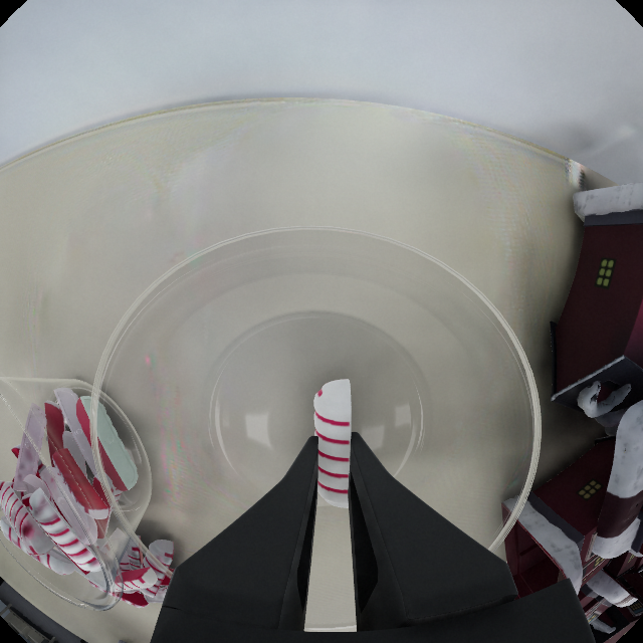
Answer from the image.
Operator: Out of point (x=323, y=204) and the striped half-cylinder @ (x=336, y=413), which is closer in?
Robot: striped half-cylinder @ (x=336, y=413)
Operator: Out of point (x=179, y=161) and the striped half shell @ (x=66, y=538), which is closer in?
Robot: striped half shell @ (x=66, y=538)
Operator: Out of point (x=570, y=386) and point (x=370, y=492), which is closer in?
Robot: point (x=370, y=492)
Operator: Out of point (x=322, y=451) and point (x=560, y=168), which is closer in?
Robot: point (x=322, y=451)
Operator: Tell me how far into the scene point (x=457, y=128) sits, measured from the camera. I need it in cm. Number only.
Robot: 12.5
